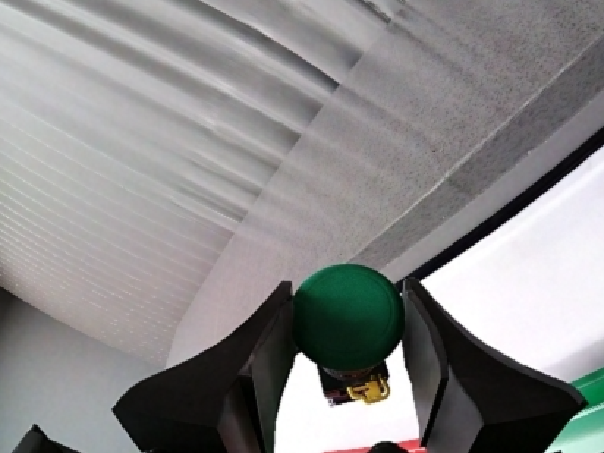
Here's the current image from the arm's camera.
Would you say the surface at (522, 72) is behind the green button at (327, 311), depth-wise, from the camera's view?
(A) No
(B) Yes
(B) Yes
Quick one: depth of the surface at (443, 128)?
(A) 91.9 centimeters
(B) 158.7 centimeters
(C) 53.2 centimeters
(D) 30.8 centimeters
(D) 30.8 centimeters
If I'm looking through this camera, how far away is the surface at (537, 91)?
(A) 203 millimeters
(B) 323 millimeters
(A) 203 millimeters
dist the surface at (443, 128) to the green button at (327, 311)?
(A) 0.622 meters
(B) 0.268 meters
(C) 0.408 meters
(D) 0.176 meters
(B) 0.268 meters
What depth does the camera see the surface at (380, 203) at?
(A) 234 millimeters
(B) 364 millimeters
(B) 364 millimeters
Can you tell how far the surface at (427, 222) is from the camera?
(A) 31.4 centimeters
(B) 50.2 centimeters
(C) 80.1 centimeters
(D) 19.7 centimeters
(A) 31.4 centimeters
